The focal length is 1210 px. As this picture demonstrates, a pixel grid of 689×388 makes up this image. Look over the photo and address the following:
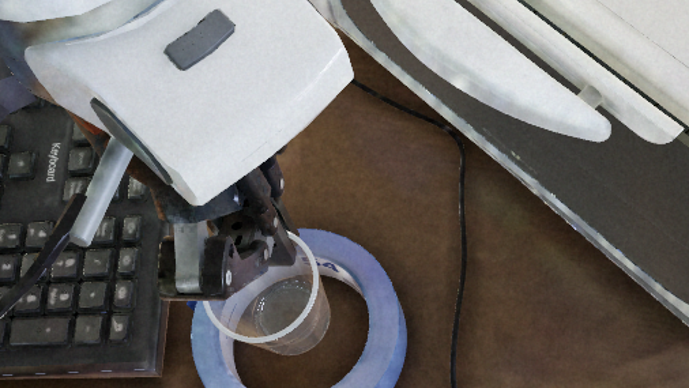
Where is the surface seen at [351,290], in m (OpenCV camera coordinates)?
(0.004, 0.051, 0.644)

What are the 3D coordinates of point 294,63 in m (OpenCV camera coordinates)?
(-0.014, -0.037, 0.340)

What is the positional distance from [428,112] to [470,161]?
0.040m

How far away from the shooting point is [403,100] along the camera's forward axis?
2.254 feet

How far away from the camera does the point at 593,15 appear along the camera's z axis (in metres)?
0.459

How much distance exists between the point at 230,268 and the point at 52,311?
9.15 inches

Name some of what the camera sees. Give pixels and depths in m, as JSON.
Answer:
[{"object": "black cable", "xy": [462, 222], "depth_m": 0.646}, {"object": "blue tape roll", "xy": [349, 255], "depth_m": 0.621}]

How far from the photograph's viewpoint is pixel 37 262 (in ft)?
1.193

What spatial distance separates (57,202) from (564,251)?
28.1 cm

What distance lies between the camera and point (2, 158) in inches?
27.43

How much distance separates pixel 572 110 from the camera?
0.450 metres

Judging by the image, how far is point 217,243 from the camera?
0.446 metres

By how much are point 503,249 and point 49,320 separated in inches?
9.58

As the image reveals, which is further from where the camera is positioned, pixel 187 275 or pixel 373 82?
pixel 373 82

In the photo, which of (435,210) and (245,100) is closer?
(245,100)

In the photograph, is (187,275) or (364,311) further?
(364,311)

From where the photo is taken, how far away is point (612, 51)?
453 mm

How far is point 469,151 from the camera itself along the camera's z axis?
66.6 cm
